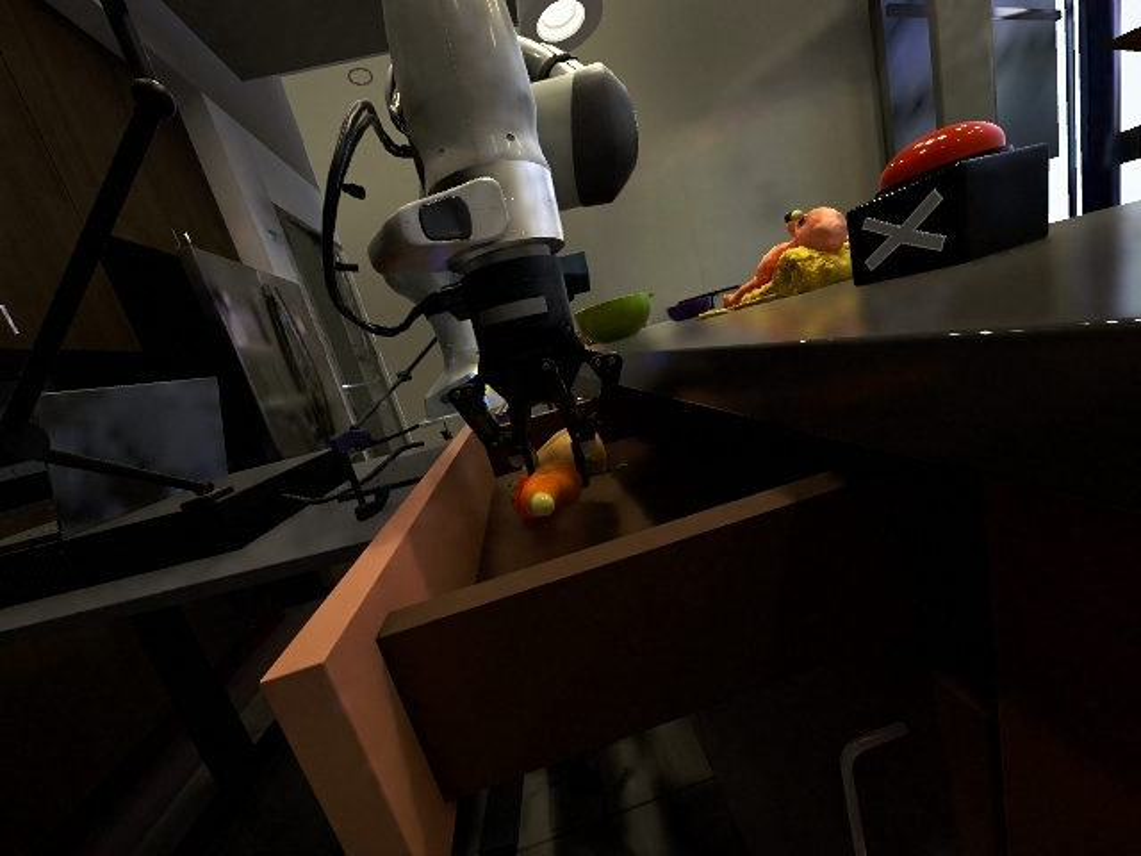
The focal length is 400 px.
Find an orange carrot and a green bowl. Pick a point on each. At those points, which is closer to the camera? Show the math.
Orange carrot: pixel (535, 500), depth ≈ 20.8 cm
Green bowl: pixel (603, 327), depth ≈ 90.9 cm
Comparison: 20.8 < 90.9
Answer: orange carrot
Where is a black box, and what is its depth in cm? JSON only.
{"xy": [927, 213], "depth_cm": 33.7}
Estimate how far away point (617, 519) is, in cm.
34.3
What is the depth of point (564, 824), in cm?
83.2
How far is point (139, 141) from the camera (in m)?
0.352
